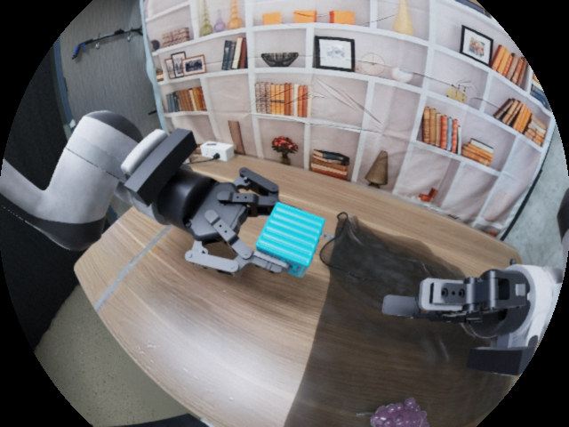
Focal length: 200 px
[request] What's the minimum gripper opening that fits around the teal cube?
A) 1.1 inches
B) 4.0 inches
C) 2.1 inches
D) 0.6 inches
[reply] C
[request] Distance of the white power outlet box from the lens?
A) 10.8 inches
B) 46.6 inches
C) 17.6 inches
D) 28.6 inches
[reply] D
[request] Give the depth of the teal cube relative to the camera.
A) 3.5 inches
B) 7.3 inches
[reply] B
